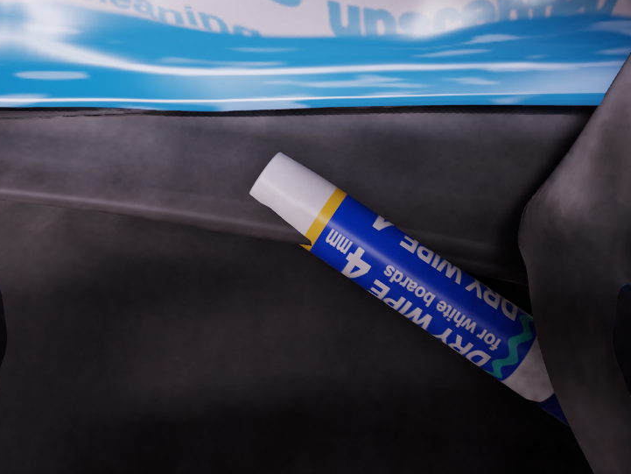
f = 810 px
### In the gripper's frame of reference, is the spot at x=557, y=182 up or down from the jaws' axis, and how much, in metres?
0.014 down

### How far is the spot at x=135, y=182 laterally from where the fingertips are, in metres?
0.043 left

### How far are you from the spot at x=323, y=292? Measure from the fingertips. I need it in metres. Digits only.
0.100

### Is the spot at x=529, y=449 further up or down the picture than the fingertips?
down

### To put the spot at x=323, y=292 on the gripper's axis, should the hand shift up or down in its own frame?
down

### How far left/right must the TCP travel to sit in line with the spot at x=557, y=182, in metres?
0.064 right

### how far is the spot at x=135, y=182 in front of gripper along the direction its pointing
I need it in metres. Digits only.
0.089

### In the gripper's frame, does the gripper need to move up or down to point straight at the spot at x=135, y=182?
down

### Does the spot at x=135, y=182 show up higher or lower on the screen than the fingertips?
higher

